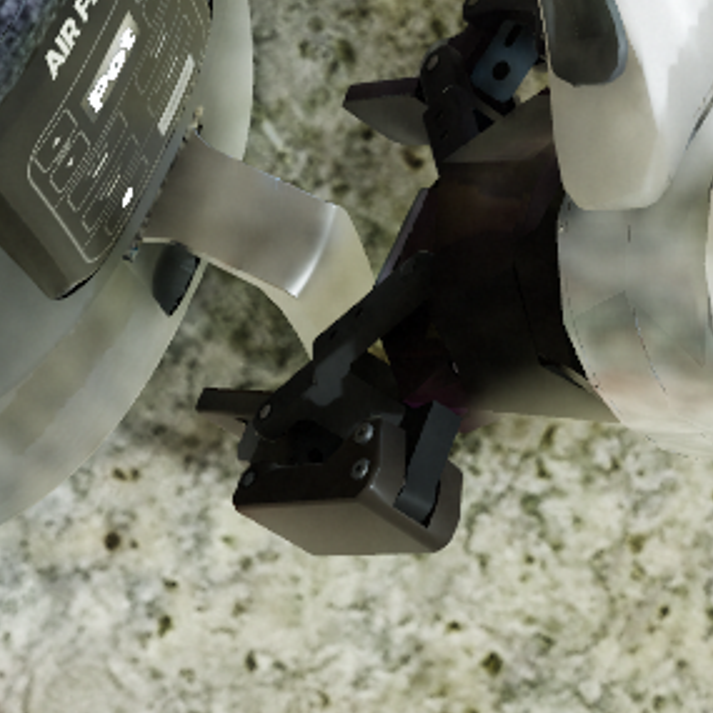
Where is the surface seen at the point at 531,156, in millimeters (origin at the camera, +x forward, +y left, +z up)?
(544, -37, 42)

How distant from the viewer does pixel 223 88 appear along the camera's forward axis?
769 mm

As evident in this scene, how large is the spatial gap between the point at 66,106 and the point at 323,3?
30.3 centimetres

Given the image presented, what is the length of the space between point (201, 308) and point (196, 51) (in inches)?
7.86

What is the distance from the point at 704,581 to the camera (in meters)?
0.870

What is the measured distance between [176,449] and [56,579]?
61 millimetres

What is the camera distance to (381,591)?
2.852 feet

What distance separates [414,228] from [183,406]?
0.898 ft

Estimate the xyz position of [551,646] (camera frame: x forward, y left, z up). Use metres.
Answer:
(0.865, -0.066, -0.098)

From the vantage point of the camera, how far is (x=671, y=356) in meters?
0.493

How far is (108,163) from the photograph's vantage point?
2.189 feet

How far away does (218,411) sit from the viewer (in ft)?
2.148

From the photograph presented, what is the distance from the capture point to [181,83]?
0.699 metres

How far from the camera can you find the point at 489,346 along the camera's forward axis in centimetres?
55.7

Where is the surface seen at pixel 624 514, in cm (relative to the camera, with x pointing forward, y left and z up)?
(87.5, -9.1, -5.4)

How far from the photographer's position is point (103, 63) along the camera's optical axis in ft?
2.082
